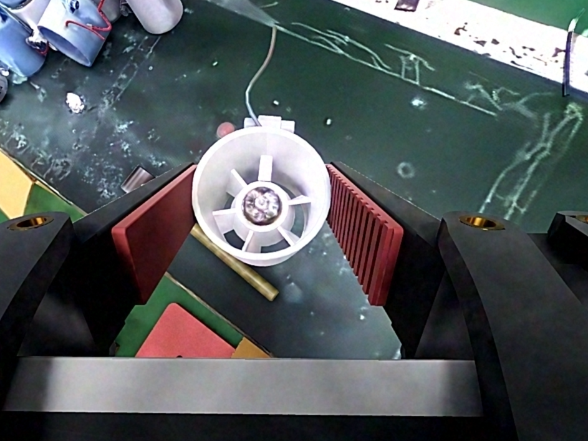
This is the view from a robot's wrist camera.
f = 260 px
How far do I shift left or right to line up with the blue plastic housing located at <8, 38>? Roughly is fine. The off-center distance of the blue plastic housing located at <8, 38> from the gripper centerline is 31 centimeters to the left.
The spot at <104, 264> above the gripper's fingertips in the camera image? No.
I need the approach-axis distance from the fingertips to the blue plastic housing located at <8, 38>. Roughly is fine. Looking down the gripper's axis, the fingertips are behind the blue plastic housing located at <8, 38> by 25 centimeters.
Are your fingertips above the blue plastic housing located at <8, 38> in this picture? No.
